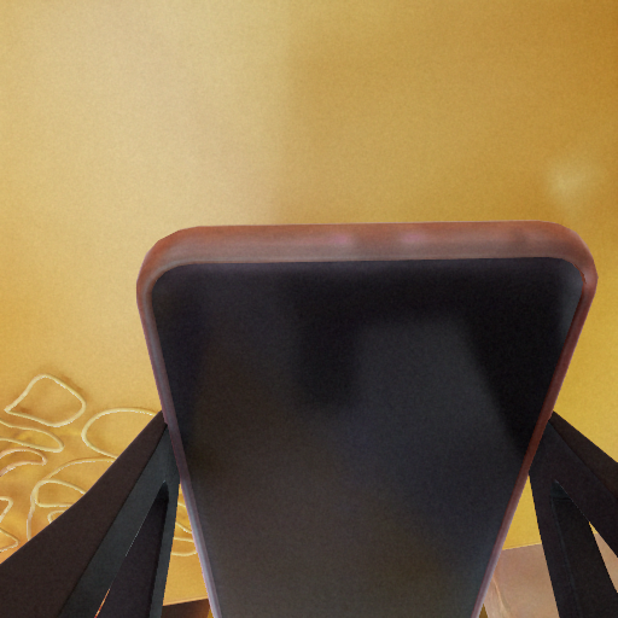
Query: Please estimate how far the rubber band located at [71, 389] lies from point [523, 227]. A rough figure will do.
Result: 0.18 meters
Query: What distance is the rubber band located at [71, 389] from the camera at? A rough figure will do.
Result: 0.23 meters
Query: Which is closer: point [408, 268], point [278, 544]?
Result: point [408, 268]
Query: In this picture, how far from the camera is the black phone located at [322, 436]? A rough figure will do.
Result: 0.13 meters
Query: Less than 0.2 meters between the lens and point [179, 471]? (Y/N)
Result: Y
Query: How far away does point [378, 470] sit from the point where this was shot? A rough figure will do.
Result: 0.14 meters
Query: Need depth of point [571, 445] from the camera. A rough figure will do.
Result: 0.12 meters
